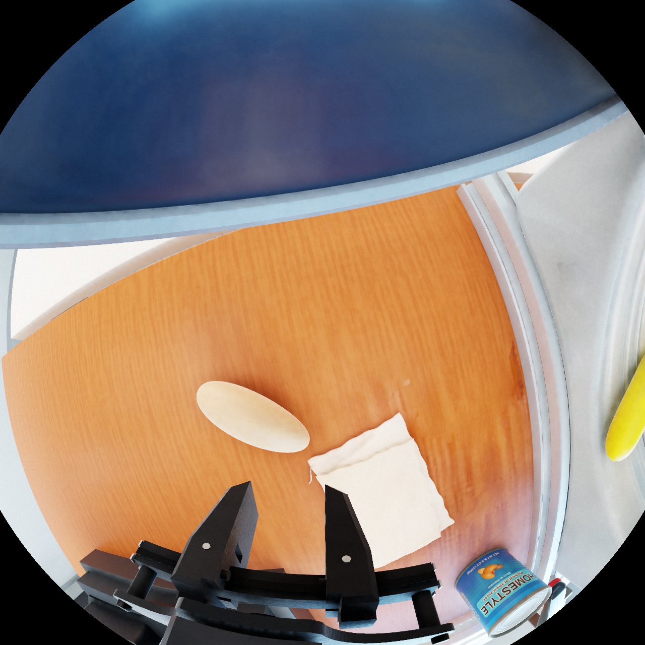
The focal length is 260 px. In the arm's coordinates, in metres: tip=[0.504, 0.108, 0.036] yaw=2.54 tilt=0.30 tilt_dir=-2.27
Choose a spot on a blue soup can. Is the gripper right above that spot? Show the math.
Blue soup can: at (472, 571)
Where the gripper would land: (297, 453)
Gap right in the image ≈ 0.153 m
Gap up in the image ≈ -0.147 m
Image right, in the arm's axes = (cos(yaw), sin(yaw)) = (cos(2.54), sin(2.54)) = (-0.824, 0.566)
Image up, in the arm's axes = (-sin(yaw), cos(yaw)) = (-0.566, -0.824)
Move = gap right × image right + gap up × image up = 0.153 × (-0.824, 0.566) + (-0.147) × (-0.566, -0.824) = (-0.043, 0.208) m
New position = tip + move = (0.504, 0.108) + (-0.043, 0.208) = (0.461, 0.316) m
Distance to move = √((-0.043)² + 0.208²) = 0.212 m
Lined up (within 0.02 m)? 0.212 ≥ 0.02, so no
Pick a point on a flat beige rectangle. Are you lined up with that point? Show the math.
Flat beige rectangle: at (415, 504)
Where the gripper would land: (297, 453)
Gap right in the image ≈ 0.083 m
Gap up in the image ≈ -0.046 m
Image right, in the arm's axes = (cos(yaw), sin(yaw)) = (cos(2.54), sin(2.54)) = (-0.824, 0.566)
Image up, in the arm's axes = (-sin(yaw), cos(yaw)) = (-0.566, -0.824)
Move = gap right × image right + gap up × image up = 0.083 × (-0.824, 0.566) + (-0.046) × (-0.566, -0.824) = (-0.042, 0.085) m
New position = tip + move = (0.504, 0.108) + (-0.042, 0.085) = (0.462, 0.193) m
Distance to move = √((-0.042)² + 0.085²) = 0.095 m
Lined up (within 0.02 m)? 0.095 ≥ 0.02, so no
